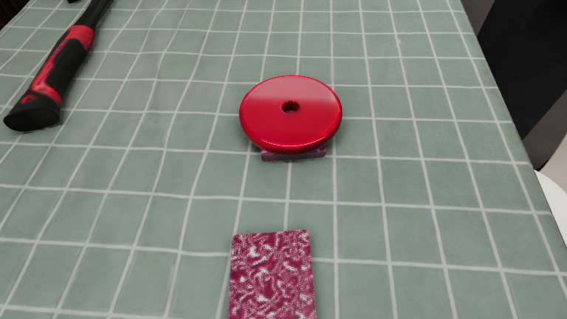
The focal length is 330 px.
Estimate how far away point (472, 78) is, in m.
0.351
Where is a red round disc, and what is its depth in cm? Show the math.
Location: (265, 103)
Edges: (239, 114), (342, 114)
Apparent size = 342 − 239 = 103 px
True size ≈ 9.4 cm
Depth = focal length × true size / apparent size = 330 × 9.4 / 103 = 30.1 cm
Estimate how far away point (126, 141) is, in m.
0.318
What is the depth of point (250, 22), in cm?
43.0
